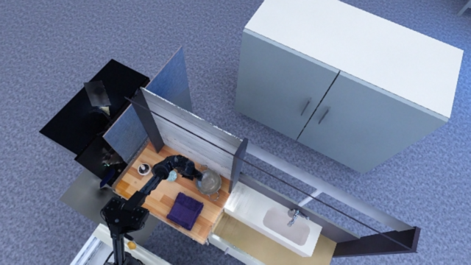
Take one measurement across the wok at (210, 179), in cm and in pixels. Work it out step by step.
Real span ≈ 9.7 cm
Endpoints: (201, 192), (216, 172)
Span in pixels = sqrt((216 - 201)^2 + (192 - 172)^2) = 25 px
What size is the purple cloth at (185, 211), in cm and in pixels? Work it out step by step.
Real span ≈ 9.9 cm
Endpoints: (173, 205), (197, 217)
Span in pixels = sqrt((197 - 173)^2 + (217 - 205)^2) = 27 px
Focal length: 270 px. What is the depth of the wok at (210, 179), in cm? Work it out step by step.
Depth = focal length * real span / span in pixels = 270 * 9.7 / 25 = 104.8 cm
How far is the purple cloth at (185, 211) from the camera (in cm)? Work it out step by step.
Depth = focal length * real span / span in pixels = 270 * 9.9 / 27 = 99.0 cm
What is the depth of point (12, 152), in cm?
162.7
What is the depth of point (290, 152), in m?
1.736
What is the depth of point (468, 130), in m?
1.888
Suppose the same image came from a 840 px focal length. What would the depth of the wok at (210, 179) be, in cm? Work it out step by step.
Depth = focal length * real span / span in pixels = 840 * 9.7 / 25 = 325.9 cm
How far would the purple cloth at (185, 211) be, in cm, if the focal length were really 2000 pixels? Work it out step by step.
Depth = focal length * real span / span in pixels = 2000 * 9.9 / 27 = 733.3 cm
